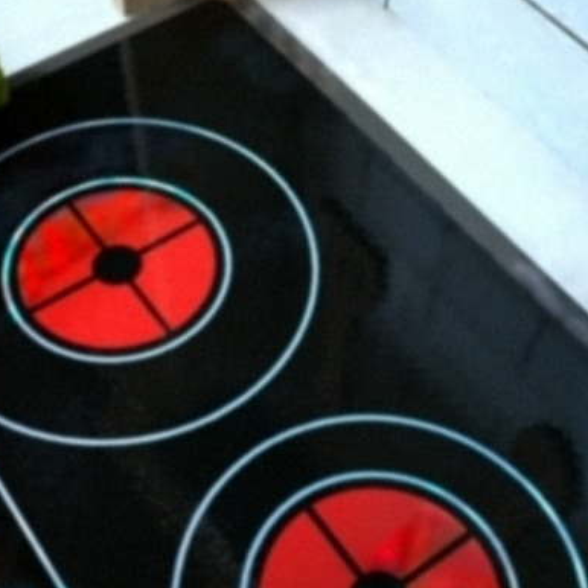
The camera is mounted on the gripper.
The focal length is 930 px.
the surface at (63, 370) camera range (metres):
0.23
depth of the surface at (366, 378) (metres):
0.23
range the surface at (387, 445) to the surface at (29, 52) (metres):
0.18
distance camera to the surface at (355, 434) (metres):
0.22
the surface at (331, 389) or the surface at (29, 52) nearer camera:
surface at (331, 389)
